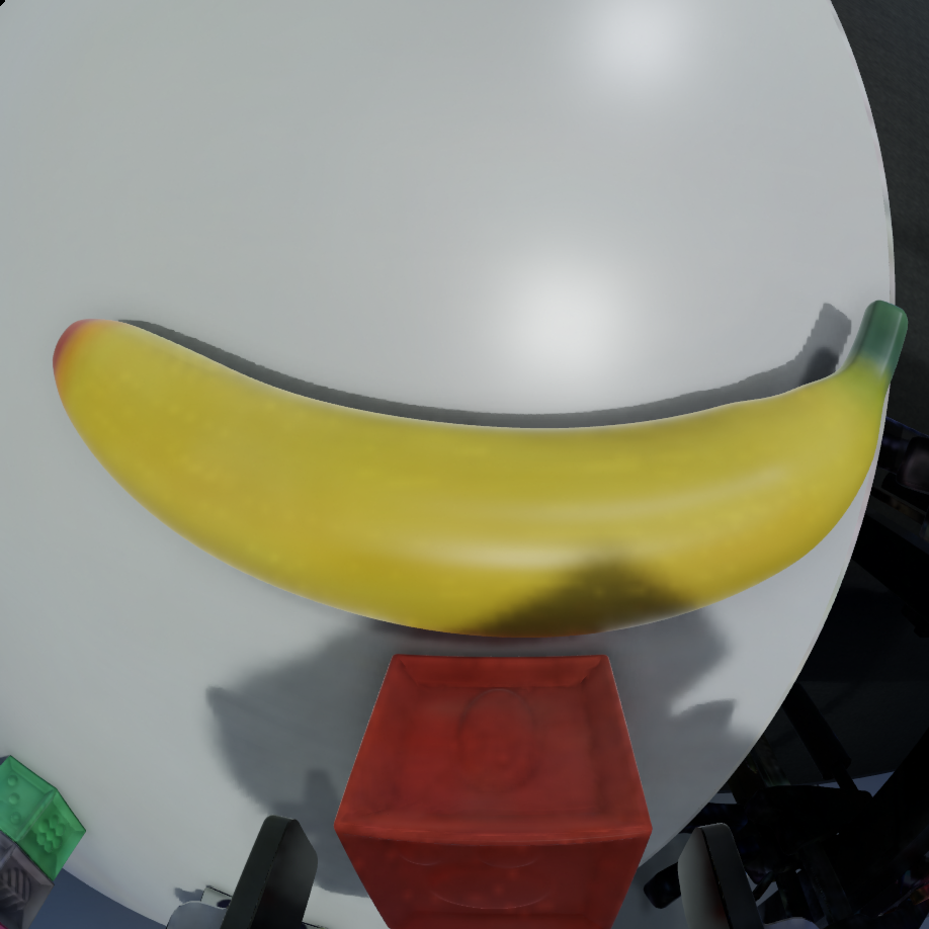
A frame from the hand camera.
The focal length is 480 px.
The side of the gripper that the spot at (x=77, y=479) is on is the left.
Measured against the claw, the spot at (x=352, y=108) lies left.
The displacement from the fingertips to the spot at (x=637, y=117) in the end-effector frame is 2.9 cm right, 15.1 cm up and 2.8 cm forward.
The forward offset of the spot at (x=352, y=108) from the gripper's fingertips along the approach axis is 2.8 cm.
